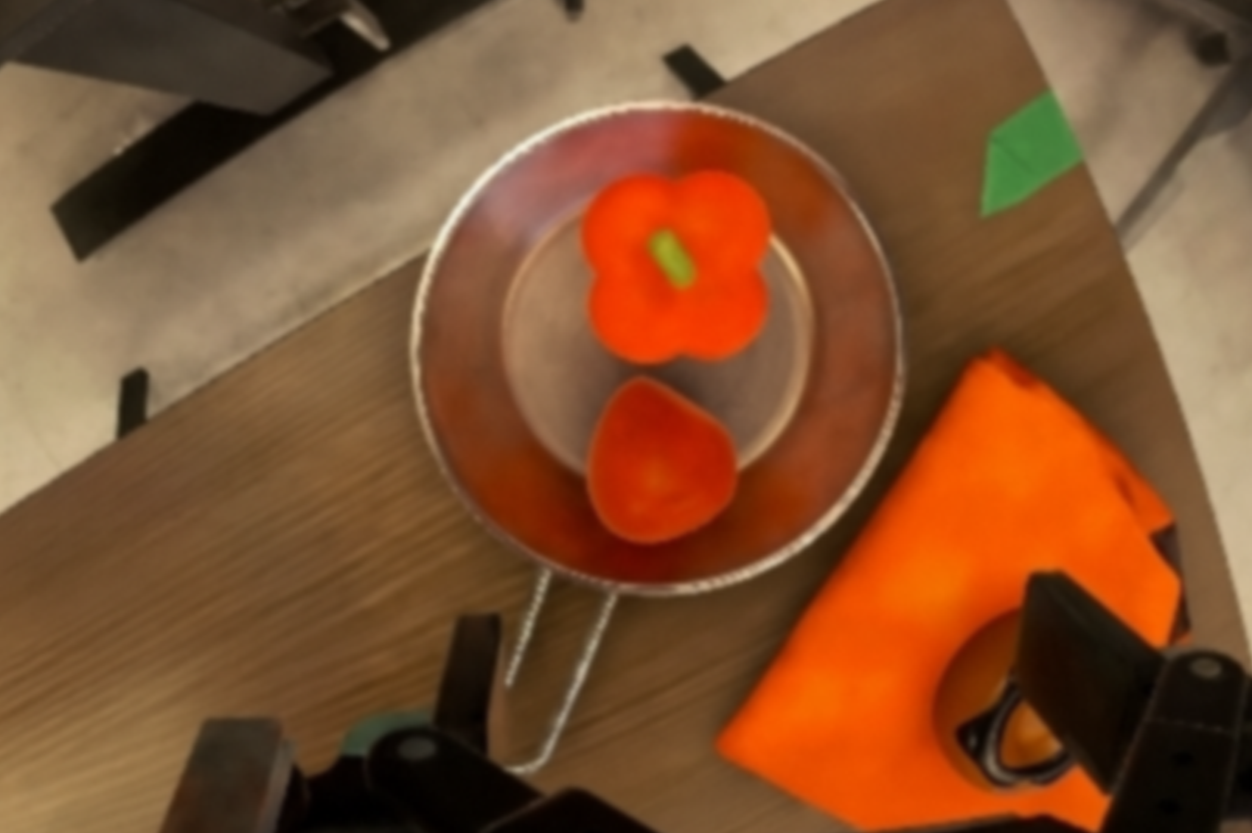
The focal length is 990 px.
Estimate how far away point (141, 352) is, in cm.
101.1
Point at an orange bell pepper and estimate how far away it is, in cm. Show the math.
Position in the image: (669, 303)
Edge pixels: (673, 180), (680, 353)
Span in pixels = √((680 - 673)² + (353 - 180)²) = 173 px
Real span ≈ 4.1 cm
Distance from the camera = focal length × real span / span in pixels = 990 × 4.1 / 173 = 23.5 cm
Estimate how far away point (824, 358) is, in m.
0.283
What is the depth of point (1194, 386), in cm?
97.7
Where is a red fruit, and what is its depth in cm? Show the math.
Position in the image: (647, 483)
Edge pixels: (593, 436), (727, 503)
Span in pixels = √((727 - 593)² + (503 - 436)²) = 150 px
Real span ≈ 4.1 cm
Distance from the camera = focal length × real span / span in pixels = 990 × 4.1 / 150 = 27.1 cm
